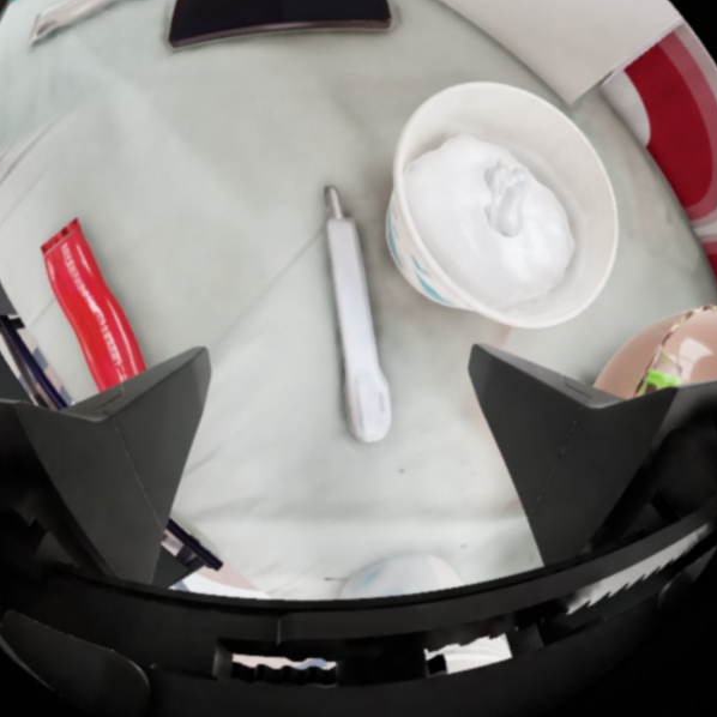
- Compute the depth of pixel (251, 408) in camera coordinates. [cm] Leave out the unit.
= 20.7
- is the white utility knife at (347, 255) further away than 30 cm from cam
= No.
- I want to know how far the long red snack bar at (65, 254) is from the camera. [cm] Leave out the unit.
= 16.4
- Tell me the distance from the viewpoint to pixel (451, 180). [cm] Leave out the unit.
= 14.7
- Is the camera more than 30 cm away from pixel (94, 178)?
= No.
- From where this photo was taken, how far away is pixel (134, 174), in cm? Leave out the unit.
= 18.1
